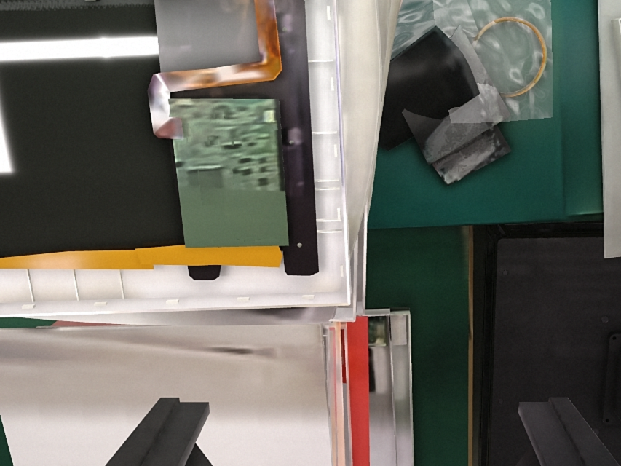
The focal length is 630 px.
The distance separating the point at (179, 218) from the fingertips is 295 millimetres.
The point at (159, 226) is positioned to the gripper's left.
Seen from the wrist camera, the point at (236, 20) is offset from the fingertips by 81 millimetres to the left.
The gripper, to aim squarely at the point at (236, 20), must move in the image up.
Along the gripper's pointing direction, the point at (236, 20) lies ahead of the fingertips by 257 millimetres.
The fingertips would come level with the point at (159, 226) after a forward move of 266 millimetres.
